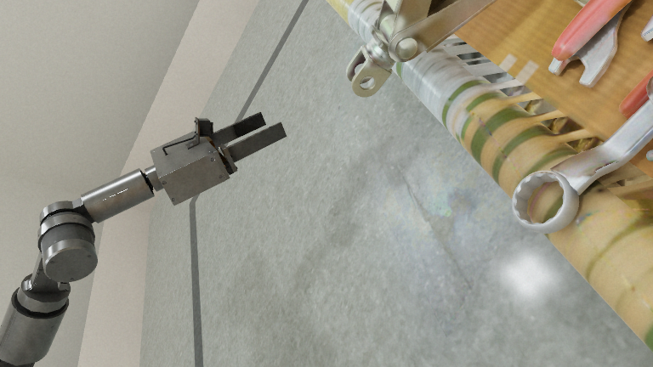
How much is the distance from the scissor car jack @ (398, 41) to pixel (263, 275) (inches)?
53.0 inches
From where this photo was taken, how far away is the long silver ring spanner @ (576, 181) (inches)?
9.1 inches
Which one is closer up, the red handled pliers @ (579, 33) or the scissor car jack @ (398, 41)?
the red handled pliers
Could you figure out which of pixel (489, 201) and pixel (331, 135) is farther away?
pixel (331, 135)
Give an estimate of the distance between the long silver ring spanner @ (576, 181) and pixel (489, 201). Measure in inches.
26.3 inches
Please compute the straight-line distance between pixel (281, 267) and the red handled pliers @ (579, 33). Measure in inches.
50.8 inches
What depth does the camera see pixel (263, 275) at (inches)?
61.5 inches
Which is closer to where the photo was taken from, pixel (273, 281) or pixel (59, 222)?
pixel (59, 222)
